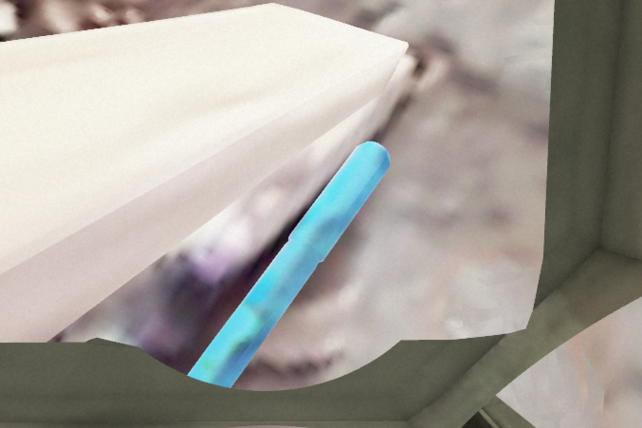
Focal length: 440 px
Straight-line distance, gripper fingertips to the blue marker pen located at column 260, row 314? 1.9 centimetres.
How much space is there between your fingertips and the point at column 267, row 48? 9.6 centimetres.
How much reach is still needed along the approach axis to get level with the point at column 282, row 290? 2.2 centimetres.
